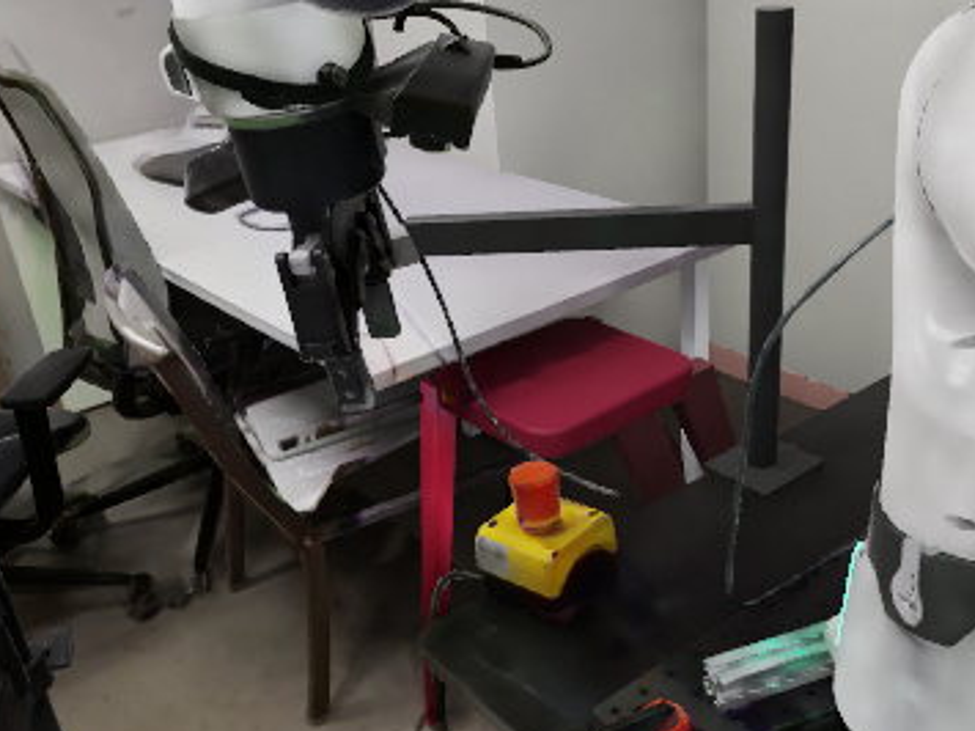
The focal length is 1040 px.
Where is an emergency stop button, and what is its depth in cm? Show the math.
Location: (556, 545)
Edge pixels: (495, 516), (614, 585)
Apparent span = √((614 − 495)² + (585 − 516)²) = 138 px
Real span ≈ 10.5 cm
Depth = focal length × real span ÷ apparent span = 1040 × 10.5 ÷ 138 = 79.1 cm
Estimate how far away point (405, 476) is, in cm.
258.7
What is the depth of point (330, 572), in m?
2.253
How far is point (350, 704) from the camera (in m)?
1.895
